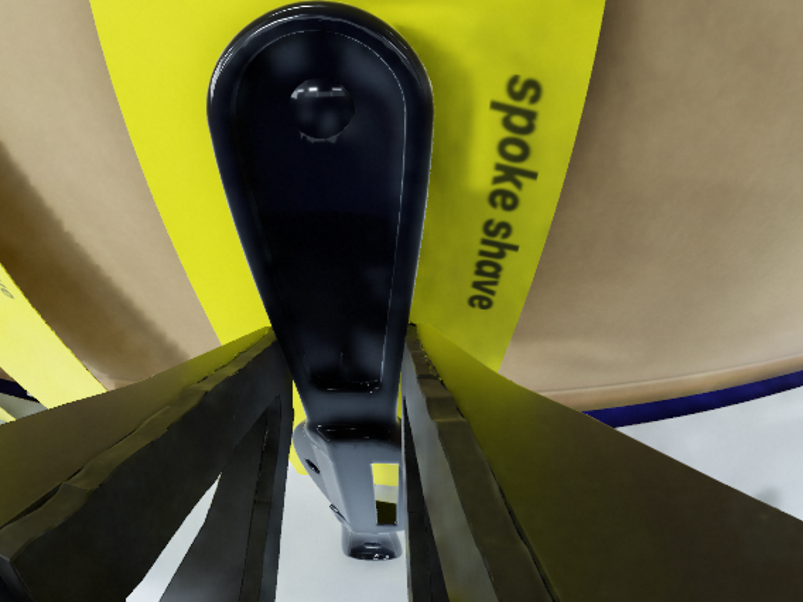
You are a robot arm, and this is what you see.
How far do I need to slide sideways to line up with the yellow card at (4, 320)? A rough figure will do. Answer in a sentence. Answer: Taken left-right from the claw, the yellow card at (4, 320) is located 0.12m to the left.
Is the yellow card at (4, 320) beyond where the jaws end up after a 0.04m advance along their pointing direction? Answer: no
